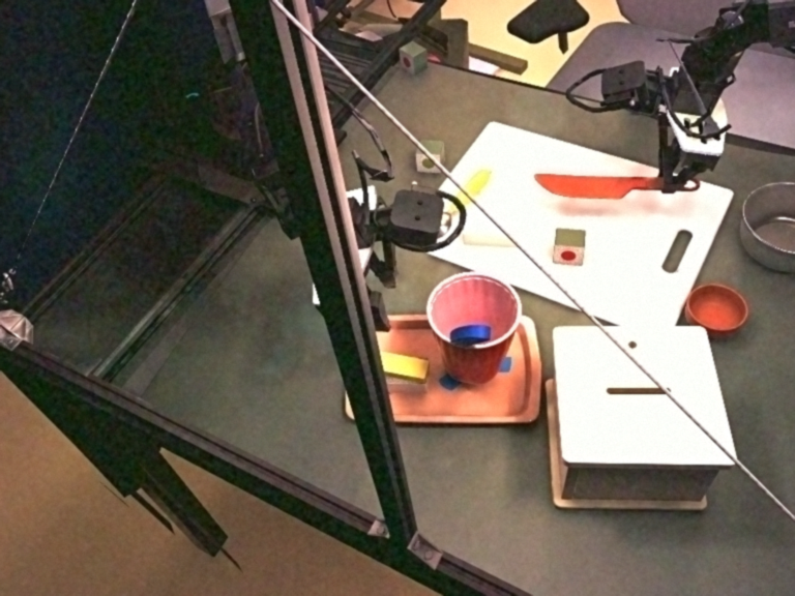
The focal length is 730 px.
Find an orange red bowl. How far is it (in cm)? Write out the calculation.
Pixel: (722, 305)
Edges: (690, 292), (740, 327)
Apparent size = sqrt((740 - 690)^2 + (327 - 292)^2) = 61 px
True size ≈ 6.8 cm
Distance from the camera = focal length * true size / apparent size = 730 * 6.8 / 61 = 81.4 cm
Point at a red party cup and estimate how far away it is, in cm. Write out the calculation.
Pixel: (472, 361)
Edges: (466, 272), (487, 382)
Apparent size = sqrt((487 - 466)^2 + (382 - 272)^2) = 112 px
True size ≈ 12.7 cm
Distance from the camera = focal length * true size / apparent size = 730 * 12.7 / 112 = 82.8 cm
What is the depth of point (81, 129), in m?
0.997
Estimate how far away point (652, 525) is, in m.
0.725
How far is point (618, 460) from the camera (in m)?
0.652
